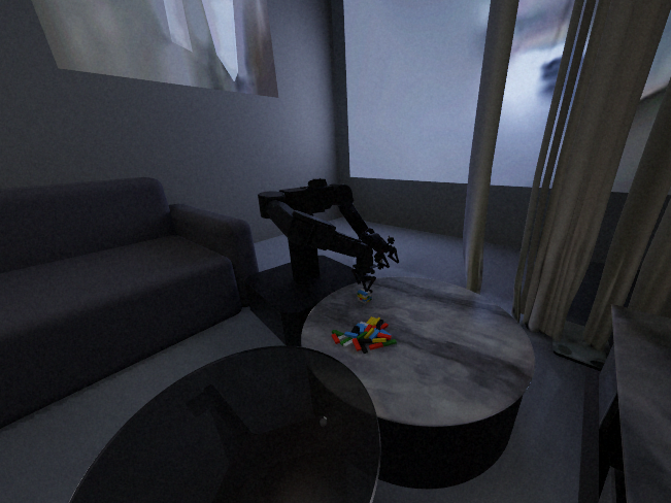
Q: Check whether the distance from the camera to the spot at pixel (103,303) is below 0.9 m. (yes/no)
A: no
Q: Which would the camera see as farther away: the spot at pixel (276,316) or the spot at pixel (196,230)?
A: spot at pixel (196,230)
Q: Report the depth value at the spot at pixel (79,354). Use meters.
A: 1.27
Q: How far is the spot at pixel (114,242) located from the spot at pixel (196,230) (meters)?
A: 0.56
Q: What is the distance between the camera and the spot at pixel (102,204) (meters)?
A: 1.91
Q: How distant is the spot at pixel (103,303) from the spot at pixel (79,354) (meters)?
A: 0.23
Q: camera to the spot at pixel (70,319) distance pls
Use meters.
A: 1.23
